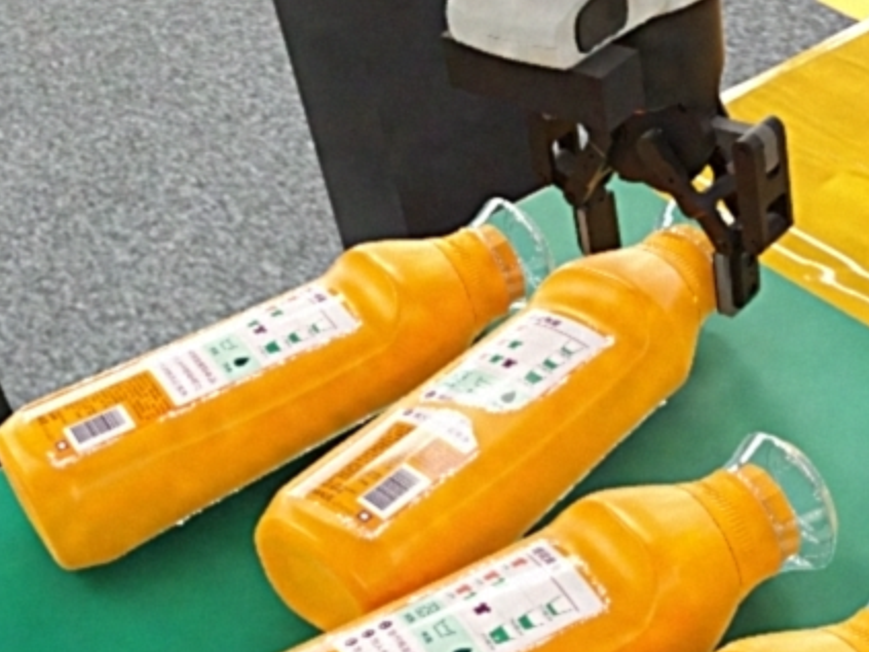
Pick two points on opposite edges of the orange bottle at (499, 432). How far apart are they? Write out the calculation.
True size ~ 8.4 cm
Edges: (446, 366), (555, 503)
Size in the image = sqrt((555 - 446)**2 + (503 - 366)**2) = 175 px
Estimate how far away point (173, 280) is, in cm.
231.6
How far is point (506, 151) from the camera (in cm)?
148.2
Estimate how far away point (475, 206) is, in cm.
149.1
